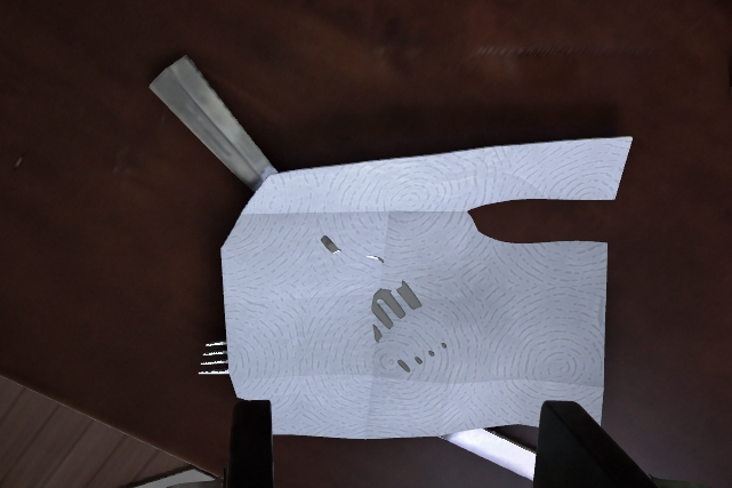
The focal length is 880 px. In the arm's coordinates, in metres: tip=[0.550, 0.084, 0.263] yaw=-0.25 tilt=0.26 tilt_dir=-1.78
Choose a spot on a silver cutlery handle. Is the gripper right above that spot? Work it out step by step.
Silver cutlery handle: at (175, 89)
Going straight down, the gripper lands at: (316, 106)
Offset right in the image ≈ -0.052 m
Offset up in the image ≈ 0.007 m
Image right, in the arm's axes = (cos(yaw), sin(yaw)) = (cos(-0.25), sin(-0.25)) = (0.969, -0.247)
Image up, in the arm's axes = (-sin(yaw), cos(yaw)) = (0.247, 0.969)
Move = offset right · image right + offset up · image up = -0.052 · (0.969, -0.247) + 0.007 · (0.247, 0.969) = (-0.049, 0.020) m
Goal = tip + move = (0.550, 0.084) + (-0.049, 0.020) = (0.501, 0.104) m
Distance to move = √((-0.049)² + 0.020²) = 0.053 m
Lined up (within 0.02 m)? 0.053 ≥ 0.02, so no
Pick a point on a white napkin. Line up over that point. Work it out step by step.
White napkin: at (310, 351)
Going straight down, the gripper lands at: (316, 106)
Offset right in the image ≈ 0.002 m
Offset up in the image ≈ -0.108 m
Image right, in the arm's axes = (cos(yaw), sin(yaw)) = (cos(-0.25), sin(-0.25)) = (0.969, -0.247)
Image up, in the arm's axes = (-sin(yaw), cos(yaw)) = (0.247, 0.969)
Move = offset right · image right + offset up · image up = 0.002 · (0.969, -0.247) + (-0.108) · (0.247, 0.969) = (-0.025, -0.105) m
Goal = tip + move = (0.550, 0.084) + (-0.025, -0.105) = (0.525, -0.021) m
Distance to move = √((-0.025)² + (-0.105)²) = 0.108 m
Lined up to begin with (within 0.02 m)? 0.108 ≥ 0.02, so no
